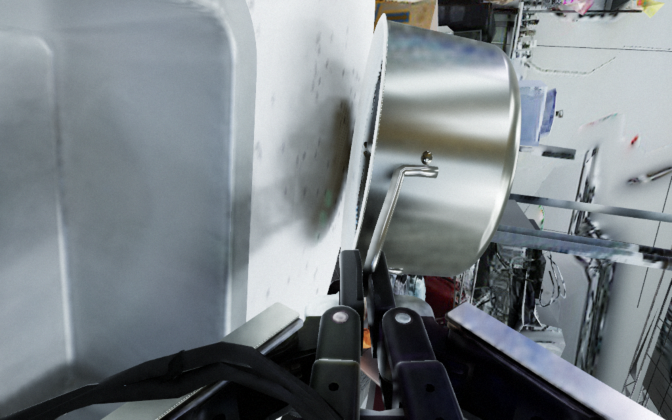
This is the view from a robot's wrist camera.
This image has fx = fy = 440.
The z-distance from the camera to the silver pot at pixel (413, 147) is 167 mm.
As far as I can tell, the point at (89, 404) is 77 mm from the camera.
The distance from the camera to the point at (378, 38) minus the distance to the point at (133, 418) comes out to 141 mm.
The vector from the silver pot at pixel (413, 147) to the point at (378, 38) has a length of 97 mm.
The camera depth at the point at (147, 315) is 171 mm.
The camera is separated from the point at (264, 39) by 162 mm.
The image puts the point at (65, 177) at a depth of 164 mm.
